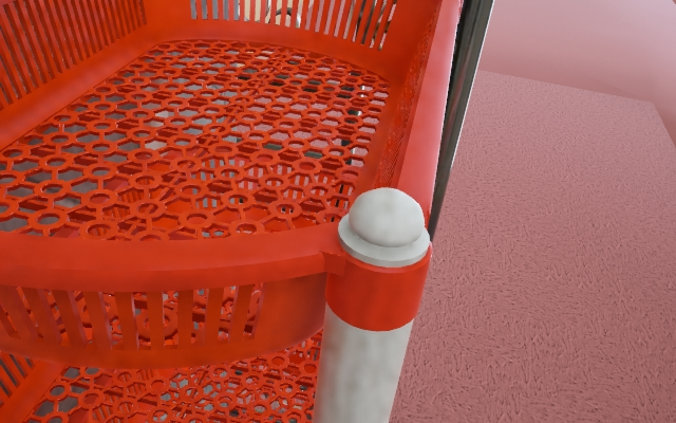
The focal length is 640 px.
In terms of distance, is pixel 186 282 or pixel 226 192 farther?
pixel 226 192

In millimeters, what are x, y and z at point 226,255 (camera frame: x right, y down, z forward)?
(-26, 10, 148)

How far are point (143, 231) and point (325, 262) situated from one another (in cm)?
11.8

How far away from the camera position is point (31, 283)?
0.141 metres

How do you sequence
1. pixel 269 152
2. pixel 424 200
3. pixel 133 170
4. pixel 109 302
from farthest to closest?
pixel 269 152, pixel 133 170, pixel 109 302, pixel 424 200

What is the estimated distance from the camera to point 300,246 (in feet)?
0.506

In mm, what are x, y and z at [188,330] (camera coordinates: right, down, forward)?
(-42, 33, 177)

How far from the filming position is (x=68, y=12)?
1.127ft

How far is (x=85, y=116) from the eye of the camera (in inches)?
12.95

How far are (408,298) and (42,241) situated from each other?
3.42 inches

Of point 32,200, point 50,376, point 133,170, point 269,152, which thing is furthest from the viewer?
point 50,376

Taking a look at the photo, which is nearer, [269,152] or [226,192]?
[226,192]

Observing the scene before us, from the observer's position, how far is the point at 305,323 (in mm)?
197

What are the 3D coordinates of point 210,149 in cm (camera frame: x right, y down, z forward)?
(-6.2, -3.0, 31.0)

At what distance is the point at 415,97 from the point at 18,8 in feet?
0.664

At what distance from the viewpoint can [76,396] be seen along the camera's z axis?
0.370m

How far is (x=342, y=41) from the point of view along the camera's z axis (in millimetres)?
440

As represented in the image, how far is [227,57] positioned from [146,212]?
19.1 centimetres

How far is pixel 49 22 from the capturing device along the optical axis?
1.073 ft

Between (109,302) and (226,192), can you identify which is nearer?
(109,302)

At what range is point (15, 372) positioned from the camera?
0.353 meters

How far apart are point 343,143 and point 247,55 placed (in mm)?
625

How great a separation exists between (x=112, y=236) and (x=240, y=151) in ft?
0.285
